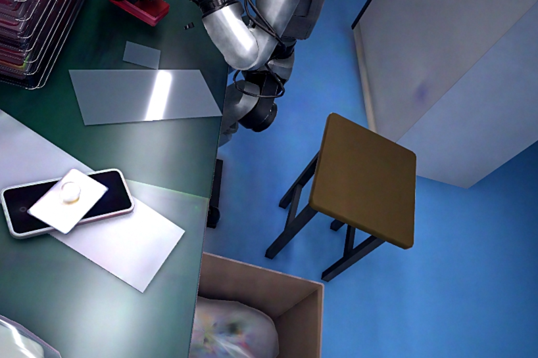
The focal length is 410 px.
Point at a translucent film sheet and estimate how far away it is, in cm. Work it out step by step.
Location: (93, 86)
Opposite edges: (77, 97), (209, 88)
Span in the image = sqrt((209 - 77)^2 + (97 - 88)^2) = 132 px
Physical span: about 23.2 cm
Distance = focal length * physical span / span in the image = 410 * 23.2 / 132 = 72.1 cm
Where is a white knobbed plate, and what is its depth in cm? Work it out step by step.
Location: (81, 188)
Opposite edges: (46, 223), (89, 176)
Span in the image = sqrt((89 - 46)^2 + (223 - 176)^2) = 64 px
Physical span: about 9.0 cm
Distance = focal length * physical span / span in the image = 410 * 9.0 / 64 = 57.7 cm
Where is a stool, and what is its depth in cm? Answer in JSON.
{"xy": [373, 197], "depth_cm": 121.9}
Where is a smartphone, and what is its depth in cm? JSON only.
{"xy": [17, 221], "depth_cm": 53.0}
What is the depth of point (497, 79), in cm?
157.9
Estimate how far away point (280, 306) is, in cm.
119.4
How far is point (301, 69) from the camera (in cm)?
216.6
